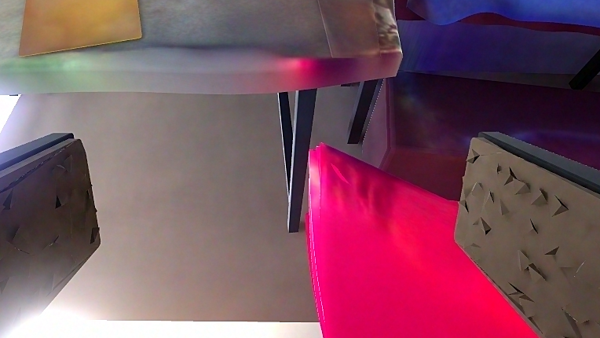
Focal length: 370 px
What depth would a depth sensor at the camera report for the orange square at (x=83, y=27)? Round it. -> It's 49 centimetres away.
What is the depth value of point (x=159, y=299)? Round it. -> Maybe 101 centimetres.
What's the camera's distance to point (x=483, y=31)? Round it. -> The camera is 142 centimetres from point (x=483, y=31).
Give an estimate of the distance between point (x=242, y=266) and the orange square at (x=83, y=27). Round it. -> I get 77 centimetres.
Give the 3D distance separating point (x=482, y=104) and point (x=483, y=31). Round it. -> Roughly 60 centimetres in a straight line.
